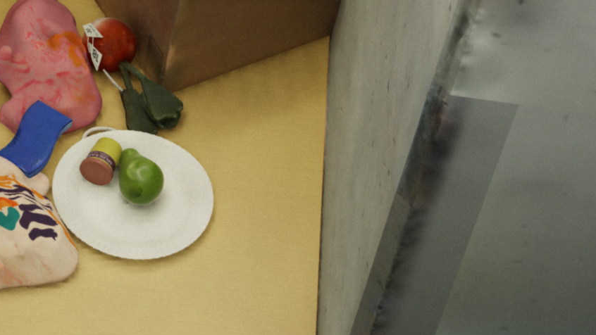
- Is the green fruit at (139, 187)'s width bigger than 0.03 metres?
1. Yes
2. No
- 1
- Guess how far the green fruit at (139, 187) is from the lens.
1. 8.2 metres
2. 11.7 metres
3. 5.8 metres
4. 4.0 metres
- 4
